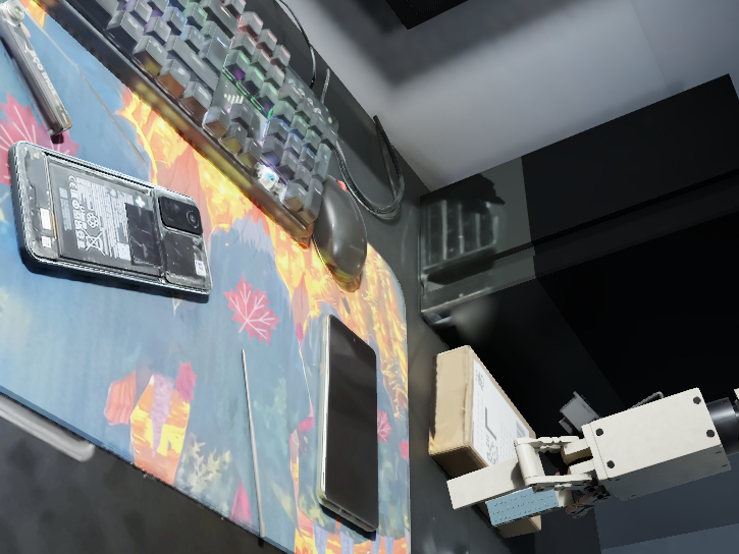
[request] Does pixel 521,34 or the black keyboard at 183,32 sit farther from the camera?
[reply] My answer is pixel 521,34.
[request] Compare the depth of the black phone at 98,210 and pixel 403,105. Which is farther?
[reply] Pixel 403,105 is the farther one.
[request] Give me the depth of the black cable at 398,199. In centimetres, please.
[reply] The camera is 94.9 cm from the black cable at 398,199.
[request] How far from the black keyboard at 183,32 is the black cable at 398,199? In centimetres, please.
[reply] ~36.6 cm
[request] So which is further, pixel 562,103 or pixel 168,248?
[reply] Pixel 562,103 is farther.
